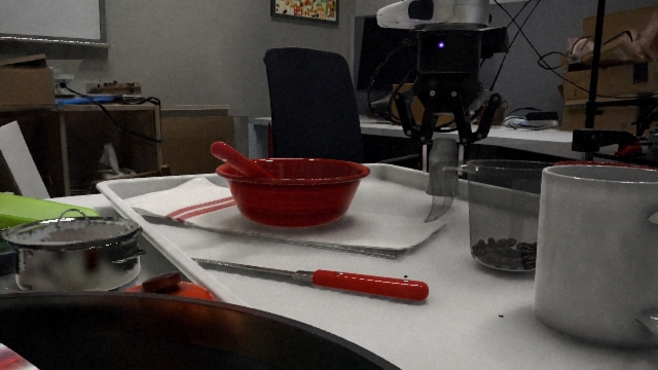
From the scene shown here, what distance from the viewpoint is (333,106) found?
209.5 centimetres

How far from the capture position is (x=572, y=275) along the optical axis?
336 mm

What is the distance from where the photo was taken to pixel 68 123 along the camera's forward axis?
7.206 ft

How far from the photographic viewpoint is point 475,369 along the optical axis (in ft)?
0.99

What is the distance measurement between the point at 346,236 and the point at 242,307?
31.6 cm

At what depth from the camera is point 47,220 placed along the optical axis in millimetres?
473

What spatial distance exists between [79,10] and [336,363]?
2.34m

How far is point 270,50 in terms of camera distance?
6.349 feet

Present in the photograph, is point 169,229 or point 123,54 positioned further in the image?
point 123,54

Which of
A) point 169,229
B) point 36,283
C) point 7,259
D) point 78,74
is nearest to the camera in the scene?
point 36,283

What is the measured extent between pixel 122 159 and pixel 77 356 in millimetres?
2246

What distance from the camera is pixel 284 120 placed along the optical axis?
192.5 cm

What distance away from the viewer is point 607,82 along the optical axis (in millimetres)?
2072

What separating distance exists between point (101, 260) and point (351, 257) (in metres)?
0.20

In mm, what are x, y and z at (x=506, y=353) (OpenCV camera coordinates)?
(100, 95, 321)

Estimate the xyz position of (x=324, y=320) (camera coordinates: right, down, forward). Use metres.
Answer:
(-0.003, 0.087, 0.364)

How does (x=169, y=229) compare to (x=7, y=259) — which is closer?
(x=7, y=259)
